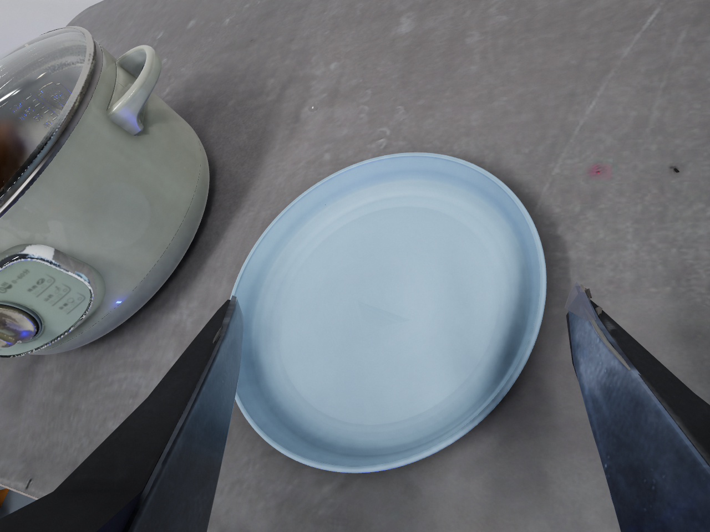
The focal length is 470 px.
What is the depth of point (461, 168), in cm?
28.4
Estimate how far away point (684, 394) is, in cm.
9.7
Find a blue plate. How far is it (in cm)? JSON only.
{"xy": [426, 255], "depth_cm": 28.9}
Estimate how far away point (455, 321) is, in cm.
26.0
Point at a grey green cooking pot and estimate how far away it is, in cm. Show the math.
Location: (122, 236)
Endpoints: (22, 355), (164, 102)
Apparent size = √((164 - 22)² + (355 - 102)²) = 290 px
Real size ≈ 21.5 cm
Depth = focal length × real size / apparent size = 470 × 21.5 / 290 = 34.8 cm
